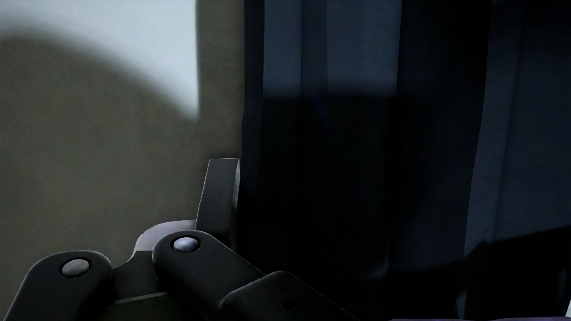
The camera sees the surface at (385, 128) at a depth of 13.3 centimeters.
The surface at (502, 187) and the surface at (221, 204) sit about 6.3 centimeters from each other.
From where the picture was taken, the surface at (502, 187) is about 14.0 centimeters away.
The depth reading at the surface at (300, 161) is 13.6 centimeters.
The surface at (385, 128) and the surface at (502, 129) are 2.5 centimeters apart.
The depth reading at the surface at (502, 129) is 13.2 centimeters.
